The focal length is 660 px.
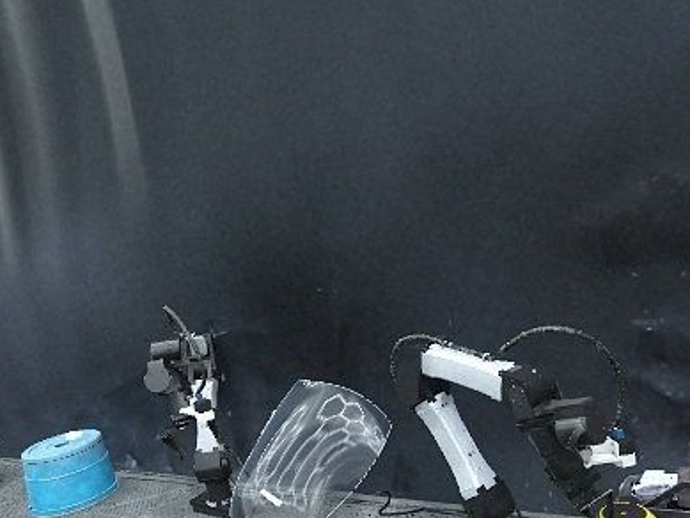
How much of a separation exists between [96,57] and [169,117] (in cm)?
36.0

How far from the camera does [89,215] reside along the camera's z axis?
2051 mm

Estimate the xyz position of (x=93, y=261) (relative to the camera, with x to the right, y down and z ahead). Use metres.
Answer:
(-0.772, 0.011, 2.056)

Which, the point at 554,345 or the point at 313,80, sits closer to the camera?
the point at 554,345

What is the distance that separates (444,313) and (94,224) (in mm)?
1159

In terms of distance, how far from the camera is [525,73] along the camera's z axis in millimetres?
1283

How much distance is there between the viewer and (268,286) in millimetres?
1688

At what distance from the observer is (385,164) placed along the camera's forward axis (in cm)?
146.9

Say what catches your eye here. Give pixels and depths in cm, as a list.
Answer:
- blue bucket [82,460]: 195.3 cm
- clear visor sheet [297,447]: 158.3 cm

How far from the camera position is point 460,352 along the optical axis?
3.896 ft

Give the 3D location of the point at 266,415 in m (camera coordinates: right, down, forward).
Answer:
(-0.213, 0.430, 1.793)

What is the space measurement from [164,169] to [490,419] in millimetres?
1087

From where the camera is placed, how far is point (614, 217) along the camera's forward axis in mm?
1228

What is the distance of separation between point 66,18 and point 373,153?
1140 mm

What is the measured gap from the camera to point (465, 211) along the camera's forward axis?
138.9cm

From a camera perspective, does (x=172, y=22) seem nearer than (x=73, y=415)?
Yes

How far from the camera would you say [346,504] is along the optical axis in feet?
5.388

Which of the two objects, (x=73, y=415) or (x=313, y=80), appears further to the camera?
(x=73, y=415)
